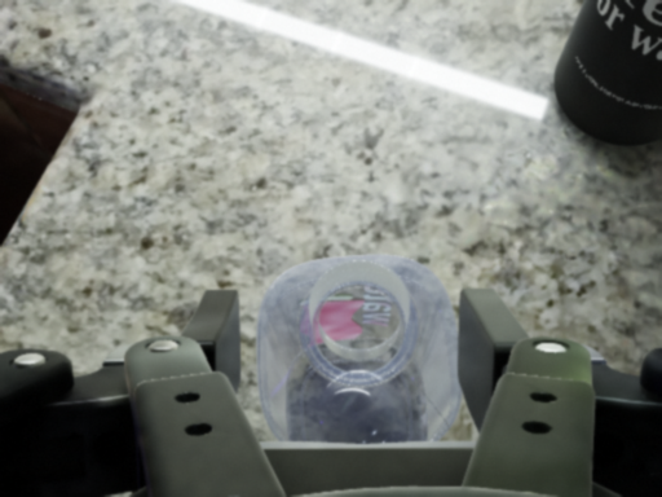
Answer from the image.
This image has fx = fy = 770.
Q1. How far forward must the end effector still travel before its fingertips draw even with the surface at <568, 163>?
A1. 23.6cm

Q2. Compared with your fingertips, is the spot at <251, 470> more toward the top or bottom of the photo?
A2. Bottom

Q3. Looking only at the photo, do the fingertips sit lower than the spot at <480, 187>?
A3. Yes

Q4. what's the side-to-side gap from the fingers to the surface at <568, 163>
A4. Right by 11.9cm

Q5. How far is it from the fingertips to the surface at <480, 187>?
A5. 24.1cm

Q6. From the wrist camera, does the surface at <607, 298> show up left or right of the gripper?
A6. Right

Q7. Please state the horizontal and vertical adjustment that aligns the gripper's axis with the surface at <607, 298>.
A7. Right by 12.9cm, then down by 5.0cm

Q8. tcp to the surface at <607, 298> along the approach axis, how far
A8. 19.6cm

